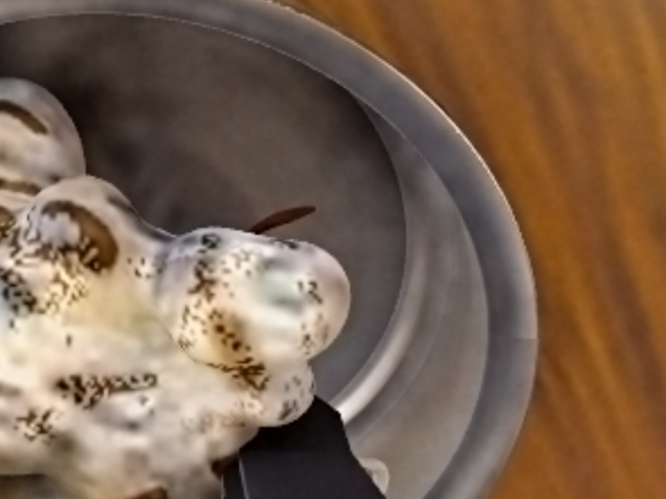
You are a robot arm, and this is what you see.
I need to know which of the spotted white toy located at 64,416 and the point at 425,34 is farther from the camera.
1. the spotted white toy located at 64,416
2. the point at 425,34
2.
Does the point at 190,317 fall at a range of less than 8in from the camera?
1. No
2. Yes
2.
Say whether the point at 640,360 sits closer to the lens than the point at 14,1 does.
1. No
2. Yes
1.
depth from camera for the point at 53,134
1. 20.9in
2. 44.7in
3. 4.5in
4. 9.7in
3.
Is the point at 366,215 or the point at 118,384 the nearer one?
1. the point at 366,215
2. the point at 118,384
2.
Q: distance between the point at 425,34 and the point at 118,384?
1. 7.9in
2. 1.4in
3. 4.4in
4. 2.4in
4.
